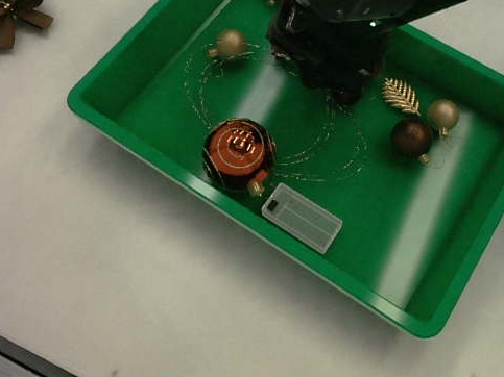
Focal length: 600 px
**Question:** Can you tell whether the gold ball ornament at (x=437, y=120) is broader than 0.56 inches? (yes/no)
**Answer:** Yes.

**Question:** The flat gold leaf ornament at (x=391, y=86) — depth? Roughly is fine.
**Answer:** Roughly 23 inches.

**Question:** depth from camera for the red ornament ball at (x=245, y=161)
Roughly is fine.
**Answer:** Roughly 20 inches.

